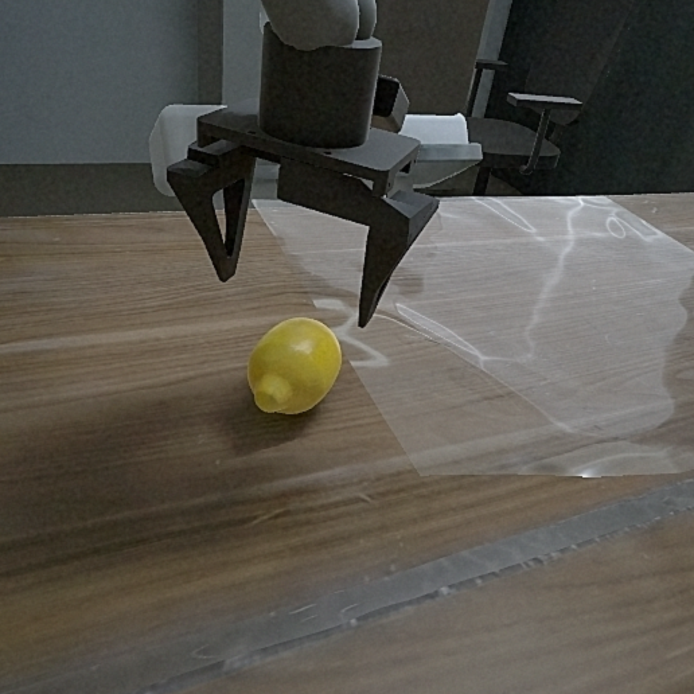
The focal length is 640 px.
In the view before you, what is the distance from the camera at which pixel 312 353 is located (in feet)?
1.302

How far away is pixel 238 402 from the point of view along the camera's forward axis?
0.428 m

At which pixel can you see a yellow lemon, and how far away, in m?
(285, 374), 0.388 m

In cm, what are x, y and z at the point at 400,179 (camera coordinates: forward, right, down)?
(107.1, 8.9, -27.8)

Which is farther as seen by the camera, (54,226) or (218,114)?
(54,226)

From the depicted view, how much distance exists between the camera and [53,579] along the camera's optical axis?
0.304 metres

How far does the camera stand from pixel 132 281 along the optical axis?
53.9 cm

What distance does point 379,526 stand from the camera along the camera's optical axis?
35.5 centimetres

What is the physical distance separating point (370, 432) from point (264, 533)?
108 mm

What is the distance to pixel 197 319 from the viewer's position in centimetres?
50.5

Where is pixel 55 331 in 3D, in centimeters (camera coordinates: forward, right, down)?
(46.8, -21.3, -1.1)

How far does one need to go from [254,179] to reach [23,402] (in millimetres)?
636

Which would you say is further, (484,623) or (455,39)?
(455,39)

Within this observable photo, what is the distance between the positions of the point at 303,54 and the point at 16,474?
26.8 centimetres

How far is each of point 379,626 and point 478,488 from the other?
0.117 m

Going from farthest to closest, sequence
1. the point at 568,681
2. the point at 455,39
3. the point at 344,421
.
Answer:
the point at 455,39 > the point at 344,421 > the point at 568,681

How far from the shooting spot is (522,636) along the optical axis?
30.9 cm

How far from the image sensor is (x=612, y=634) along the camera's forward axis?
1.039 ft
